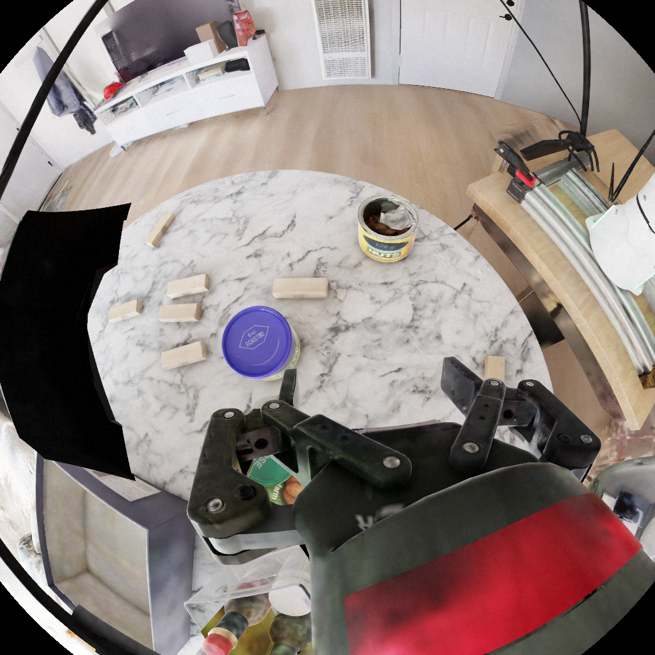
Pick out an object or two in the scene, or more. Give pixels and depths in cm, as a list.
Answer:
- wooden block (116, 311): 42.1 cm
- blue lid (243, 343): 32.1 cm

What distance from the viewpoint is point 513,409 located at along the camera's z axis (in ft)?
0.364

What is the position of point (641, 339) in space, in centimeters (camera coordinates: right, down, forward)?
(59.3, 2.2, 30.1)

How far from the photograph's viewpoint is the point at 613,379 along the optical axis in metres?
0.334

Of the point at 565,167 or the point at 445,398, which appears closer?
the point at 445,398

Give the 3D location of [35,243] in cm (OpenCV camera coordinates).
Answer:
(-1.6, -0.5, 0.9)

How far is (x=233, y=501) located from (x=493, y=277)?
1.437 feet

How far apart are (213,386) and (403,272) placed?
1.039 ft

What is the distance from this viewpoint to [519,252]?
473 mm

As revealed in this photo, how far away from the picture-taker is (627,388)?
1.025 feet

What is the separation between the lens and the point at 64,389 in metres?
0.012

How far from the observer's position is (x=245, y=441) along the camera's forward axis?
0.105 metres

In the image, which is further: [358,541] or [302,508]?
[302,508]

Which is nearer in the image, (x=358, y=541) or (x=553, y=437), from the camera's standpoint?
(x=358, y=541)

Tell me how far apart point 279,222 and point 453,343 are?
1.090 feet

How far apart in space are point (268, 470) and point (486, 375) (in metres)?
0.305

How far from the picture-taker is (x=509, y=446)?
3.10 inches

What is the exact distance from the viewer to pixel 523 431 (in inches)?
4.37
